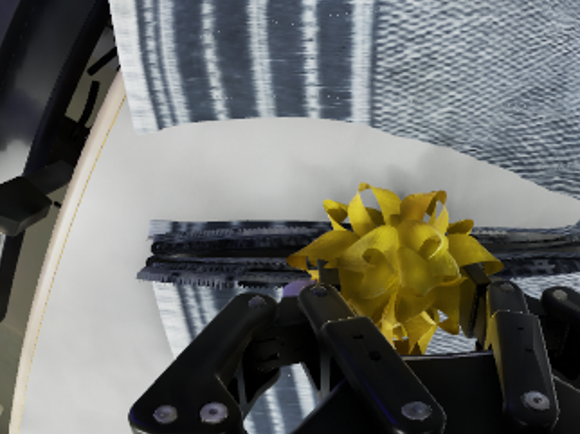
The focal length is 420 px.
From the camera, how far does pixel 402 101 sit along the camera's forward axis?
0.162m

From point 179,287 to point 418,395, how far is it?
0.456ft

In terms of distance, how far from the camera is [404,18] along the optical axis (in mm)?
141

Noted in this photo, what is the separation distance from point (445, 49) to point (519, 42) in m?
0.034

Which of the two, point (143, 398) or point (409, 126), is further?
point (409, 126)

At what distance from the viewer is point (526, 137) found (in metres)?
0.164

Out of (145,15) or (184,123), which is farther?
(184,123)

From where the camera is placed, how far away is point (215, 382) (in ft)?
0.276

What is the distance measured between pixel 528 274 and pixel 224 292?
136 millimetres

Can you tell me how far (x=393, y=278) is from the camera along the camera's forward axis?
0.148 m

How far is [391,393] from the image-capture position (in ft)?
0.241

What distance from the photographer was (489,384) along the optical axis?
8.1 cm

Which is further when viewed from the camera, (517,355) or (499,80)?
(499,80)

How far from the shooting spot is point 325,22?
0.143 meters

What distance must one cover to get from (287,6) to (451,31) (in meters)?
0.063

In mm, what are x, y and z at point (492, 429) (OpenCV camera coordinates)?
(39, 41, 68)

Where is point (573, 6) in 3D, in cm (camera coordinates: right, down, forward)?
(12.2, -9.4, 13.9)
